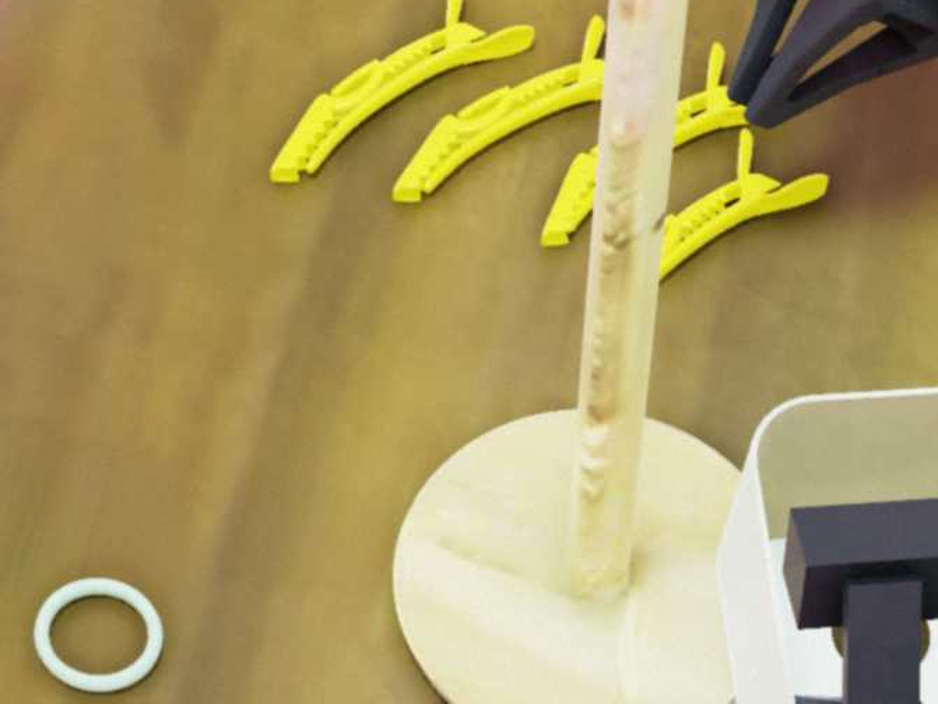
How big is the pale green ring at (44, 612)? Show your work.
Actual size ≈ 4.2 cm
Edge pixels: (35, 634), (161, 634)
Size in the image = 161 - 35 = 126 px
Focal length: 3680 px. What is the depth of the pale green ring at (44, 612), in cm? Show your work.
Distance = focal length · actual size / size in the image = 3680 · 4.2 / 126 = 122.7 cm
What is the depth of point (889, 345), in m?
1.335
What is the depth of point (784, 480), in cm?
119.8
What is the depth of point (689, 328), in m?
1.333
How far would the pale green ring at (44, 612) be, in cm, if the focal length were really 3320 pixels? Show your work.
Distance = focal length · actual size / size in the image = 3320 · 4.2 / 126 = 110.7 cm
